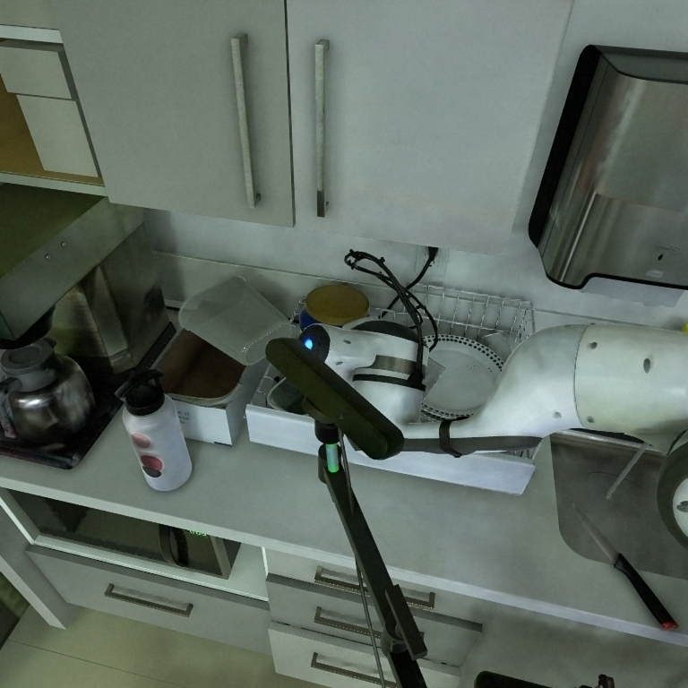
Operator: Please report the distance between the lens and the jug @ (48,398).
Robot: 1002 mm
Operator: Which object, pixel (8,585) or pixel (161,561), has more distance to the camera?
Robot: pixel (8,585)
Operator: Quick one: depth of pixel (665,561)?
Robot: 1080 mm
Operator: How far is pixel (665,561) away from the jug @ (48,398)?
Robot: 1305 mm
